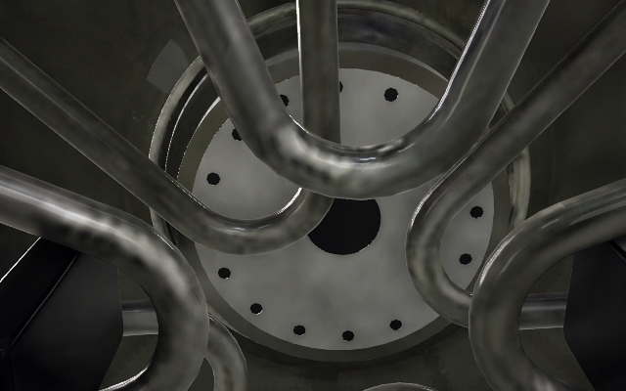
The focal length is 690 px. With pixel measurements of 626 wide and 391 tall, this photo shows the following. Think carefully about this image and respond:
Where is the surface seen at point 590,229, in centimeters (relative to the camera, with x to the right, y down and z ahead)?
(3.4, 0.4, 8.5)

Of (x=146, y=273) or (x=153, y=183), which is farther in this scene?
(x=153, y=183)

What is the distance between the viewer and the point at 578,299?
10.2 cm

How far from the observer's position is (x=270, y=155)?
82 mm

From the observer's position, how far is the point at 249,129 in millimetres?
81

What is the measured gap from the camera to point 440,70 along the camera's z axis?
0.161 meters

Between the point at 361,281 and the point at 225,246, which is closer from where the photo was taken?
the point at 225,246

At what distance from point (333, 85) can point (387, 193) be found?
0.121 ft

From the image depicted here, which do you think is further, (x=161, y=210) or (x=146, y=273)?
(x=161, y=210)

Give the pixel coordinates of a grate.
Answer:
(505,32)

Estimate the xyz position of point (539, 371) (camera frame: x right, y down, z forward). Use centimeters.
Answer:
(3.1, 2.4, 9.5)

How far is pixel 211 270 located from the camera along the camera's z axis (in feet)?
0.538

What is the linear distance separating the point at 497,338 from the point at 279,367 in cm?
12.0

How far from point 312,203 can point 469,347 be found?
0.328 feet

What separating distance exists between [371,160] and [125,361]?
0.143 meters

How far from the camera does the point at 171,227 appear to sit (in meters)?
0.176

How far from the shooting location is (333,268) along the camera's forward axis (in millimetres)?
164

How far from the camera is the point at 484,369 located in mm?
93
